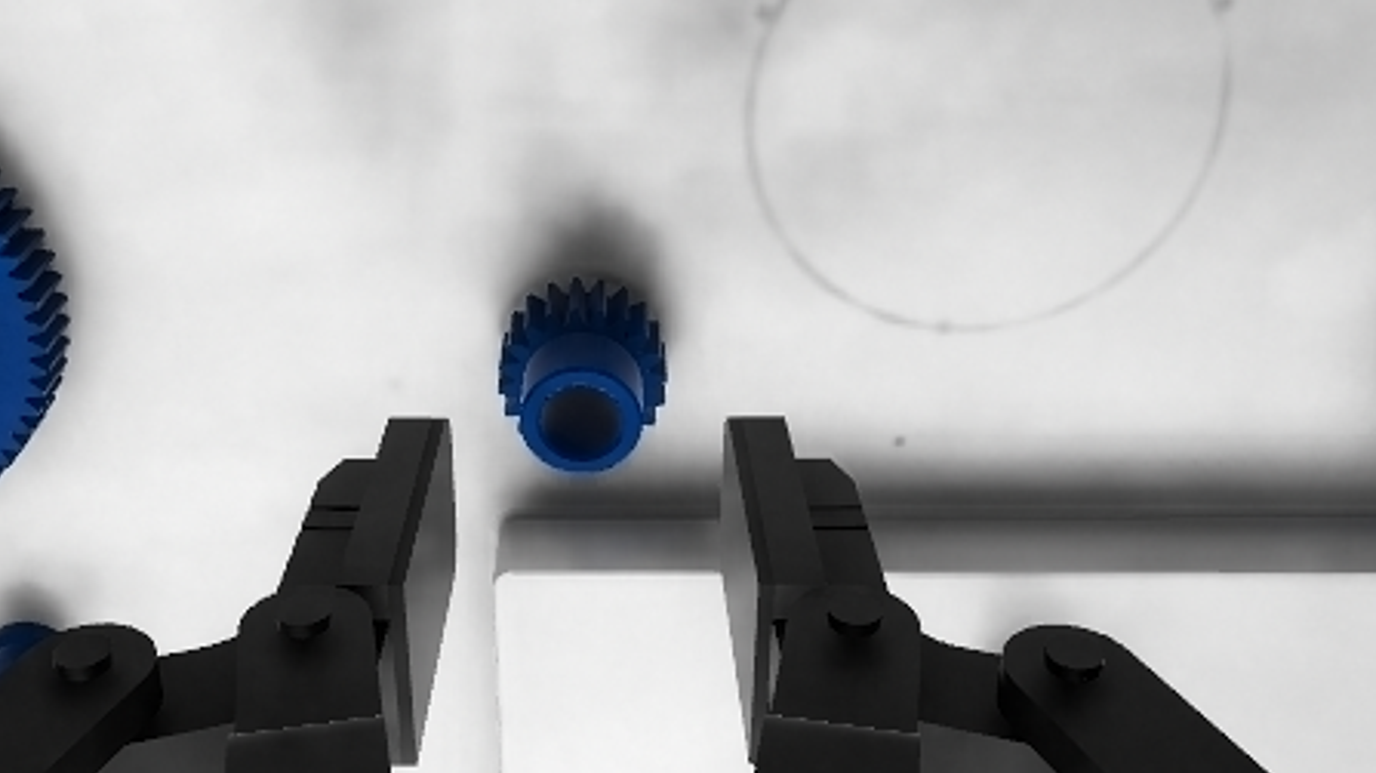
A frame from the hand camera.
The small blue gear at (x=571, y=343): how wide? I'd put it at 0.9 inches.
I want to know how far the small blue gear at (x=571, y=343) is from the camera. It's 7.6 inches away.
